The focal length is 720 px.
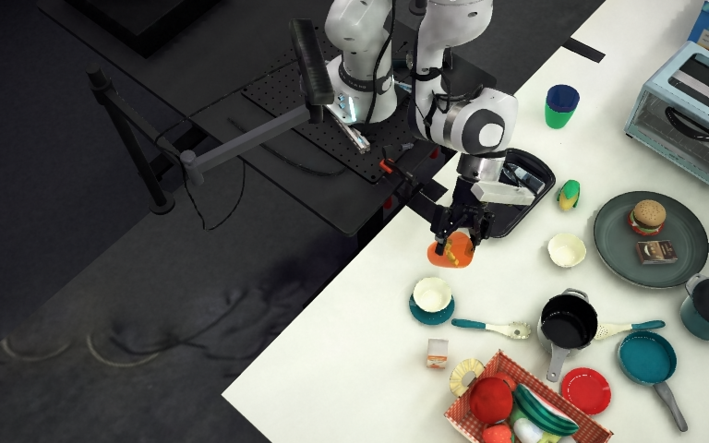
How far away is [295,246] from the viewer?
101.39 inches

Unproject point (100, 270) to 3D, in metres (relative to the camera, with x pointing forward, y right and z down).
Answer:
(2.561, -0.903, 0.175)

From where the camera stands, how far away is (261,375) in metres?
1.526

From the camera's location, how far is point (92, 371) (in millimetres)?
2370

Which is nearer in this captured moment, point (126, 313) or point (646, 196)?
point (646, 196)

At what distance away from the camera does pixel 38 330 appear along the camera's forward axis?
8.048 feet

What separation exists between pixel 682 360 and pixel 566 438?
0.347 metres

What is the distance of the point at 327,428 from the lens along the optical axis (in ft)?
4.796

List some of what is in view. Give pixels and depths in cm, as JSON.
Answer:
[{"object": "red plush apple", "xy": [495, 391], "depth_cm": 136.9}, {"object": "light blue appliance", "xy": [672, 133], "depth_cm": 166.0}, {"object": "teal pot", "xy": [698, 326], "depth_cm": 148.8}, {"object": "orange cup", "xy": [461, 245], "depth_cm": 154.2}, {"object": "teal frying pan", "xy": [646, 366], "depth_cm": 149.5}, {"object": "black pot", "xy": [574, 323], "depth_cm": 153.8}]

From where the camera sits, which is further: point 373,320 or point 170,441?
point 170,441

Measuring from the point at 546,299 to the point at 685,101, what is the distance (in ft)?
1.753

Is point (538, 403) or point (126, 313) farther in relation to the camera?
point (126, 313)

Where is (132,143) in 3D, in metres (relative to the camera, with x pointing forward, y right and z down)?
(1.510, -0.465, -0.163)

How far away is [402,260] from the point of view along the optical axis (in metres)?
1.650

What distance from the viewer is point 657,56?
192.9 cm

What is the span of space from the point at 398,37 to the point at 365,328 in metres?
0.843

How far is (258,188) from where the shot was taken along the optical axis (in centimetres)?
271.1

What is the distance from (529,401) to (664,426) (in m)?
0.294
